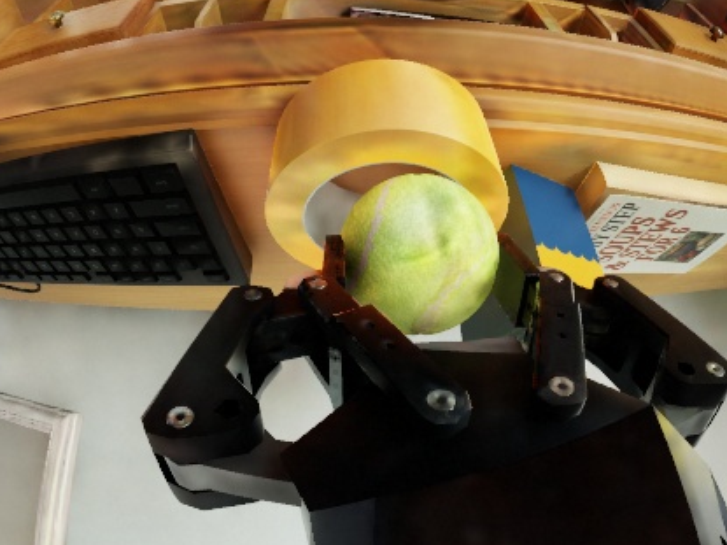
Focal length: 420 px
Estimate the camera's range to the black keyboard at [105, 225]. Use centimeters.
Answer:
23.2
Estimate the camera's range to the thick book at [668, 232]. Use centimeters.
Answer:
25.6
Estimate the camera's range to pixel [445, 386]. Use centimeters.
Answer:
7.9
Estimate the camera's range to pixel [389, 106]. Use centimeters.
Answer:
15.1
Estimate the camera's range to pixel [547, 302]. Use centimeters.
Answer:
10.5
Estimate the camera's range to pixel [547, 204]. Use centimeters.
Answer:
22.3
